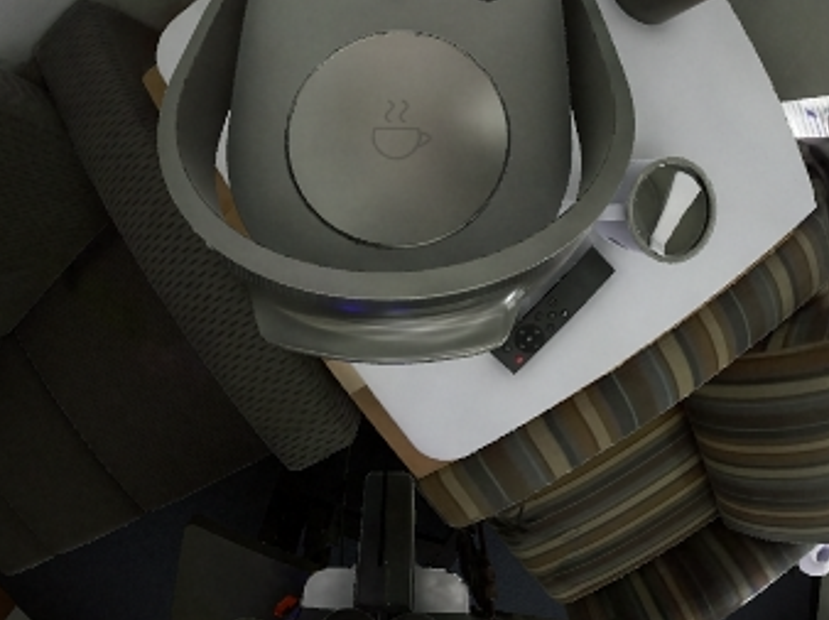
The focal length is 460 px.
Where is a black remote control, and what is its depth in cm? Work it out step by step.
Pixel: (582, 275)
Opposite edges: (500, 362), (605, 257)
Apparent size = sqrt((605 - 500)**2 + (362 - 257)**2) = 148 px
Real size ~ 15.2 cm
Depth = focal length * real size / apparent size = 460 * 15.2 / 148 = 47.2 cm
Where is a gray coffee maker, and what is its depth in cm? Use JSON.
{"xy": [442, 194], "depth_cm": 12.0}
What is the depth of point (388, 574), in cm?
8.3
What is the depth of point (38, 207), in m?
0.482
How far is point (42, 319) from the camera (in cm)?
71.5
